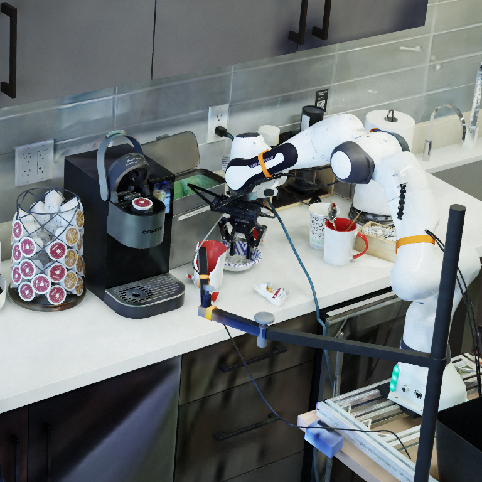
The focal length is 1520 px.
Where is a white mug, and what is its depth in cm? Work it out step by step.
Position in the image: (342, 248)
Opposite edges: (346, 218), (346, 264)
Apparent span = 264 − 218 = 46 px
Physical span ≈ 13.1 cm
Depth = focal length × physical span ÷ apparent span = 1520 × 13.1 ÷ 46 = 432.9 cm
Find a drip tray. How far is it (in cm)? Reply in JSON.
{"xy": [146, 297], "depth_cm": 391.6}
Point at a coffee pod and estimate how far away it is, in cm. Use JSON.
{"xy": [73, 231], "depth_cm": 382.2}
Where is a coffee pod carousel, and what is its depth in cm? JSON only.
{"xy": [32, 236], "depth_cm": 384.1}
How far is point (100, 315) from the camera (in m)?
3.893
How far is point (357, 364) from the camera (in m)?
4.224
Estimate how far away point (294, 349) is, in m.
4.105
